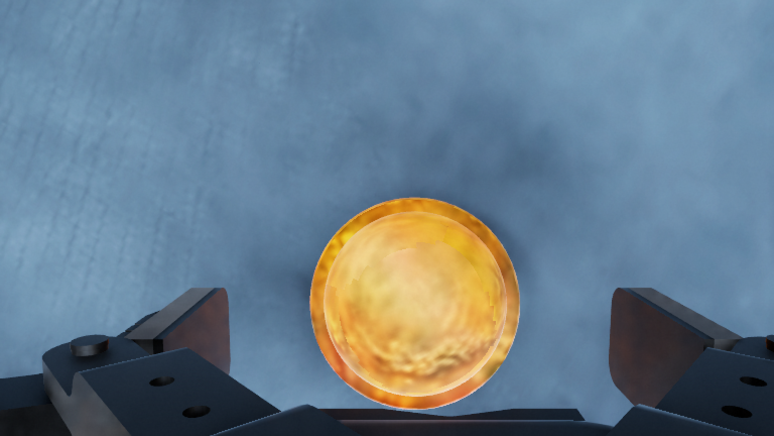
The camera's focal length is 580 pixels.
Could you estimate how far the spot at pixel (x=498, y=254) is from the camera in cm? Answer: 14.4 cm
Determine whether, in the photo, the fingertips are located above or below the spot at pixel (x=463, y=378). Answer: Above
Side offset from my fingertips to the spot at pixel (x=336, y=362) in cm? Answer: Left by 2.0 cm
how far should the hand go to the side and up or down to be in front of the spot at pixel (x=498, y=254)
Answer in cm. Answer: Right by 2.0 cm and up by 1.4 cm
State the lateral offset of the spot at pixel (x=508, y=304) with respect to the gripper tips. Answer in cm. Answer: Right by 2.3 cm
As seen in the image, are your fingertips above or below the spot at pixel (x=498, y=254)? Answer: Below
